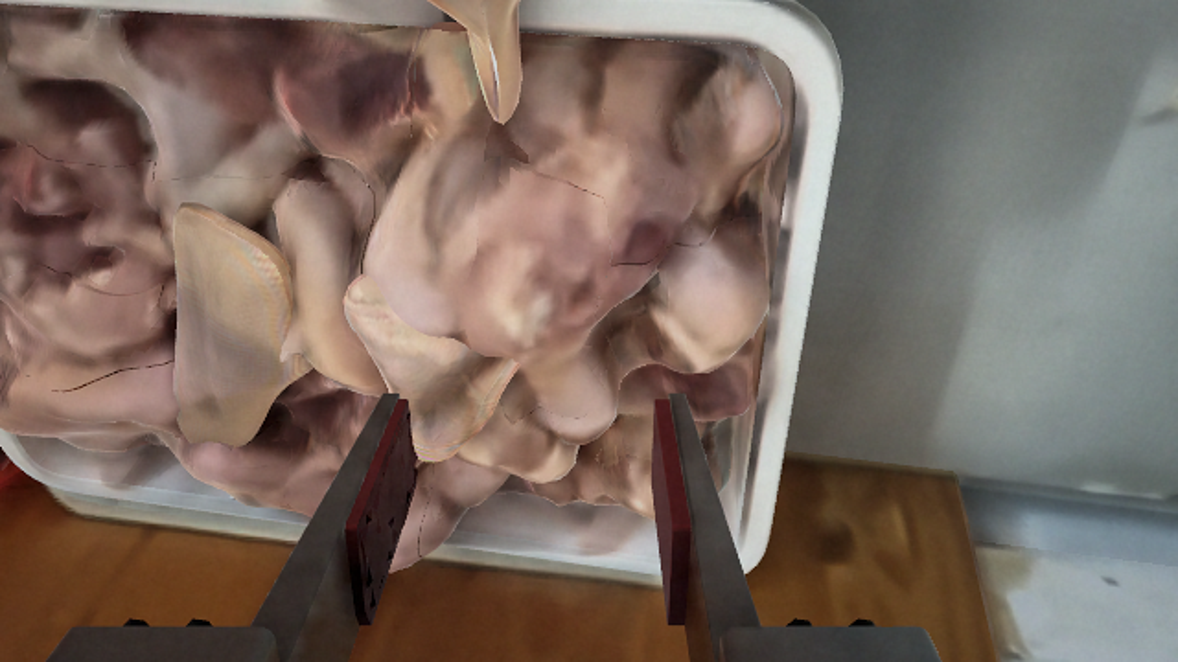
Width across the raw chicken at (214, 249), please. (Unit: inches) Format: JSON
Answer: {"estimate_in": 1.7}
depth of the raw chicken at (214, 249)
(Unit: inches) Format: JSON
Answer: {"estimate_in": 11.6}
